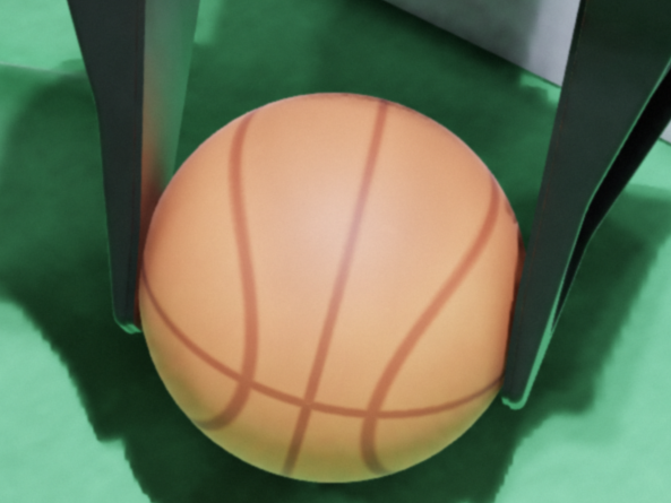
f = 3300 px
(1) How much distance separates the camera from the orange basketball at 359,326?
a. 0.474 m
b. 0.302 m
Solution: a.
(2) Taking point 157,196 as the reference, how far behind it is point 430,101 in depth?
a. 0.083 m
b. 0.166 m
c. 0.021 m
d. 0.042 m
Solution: a.
(3) Can you estimate how far point 225,219 is from point 430,101?
a. 0.113 m
b. 0.247 m
c. 0.052 m
Solution: a.
(4) What's the depth of point 420,309 in this frame?
a. 0.476 m
b. 0.708 m
Solution: a.
(5) Would you say point 637,291 sits under 0.82 m away from the camera?
a. No
b. Yes
Solution: b.
(6) Work out how far point 72,461 is from the camera's viewpoint.
a. 0.528 m
b. 0.291 m
Solution: a.
(7) Work out how far point 225,219 is from the camera's viewpoint.
a. 0.480 m
b. 0.678 m
Solution: a.
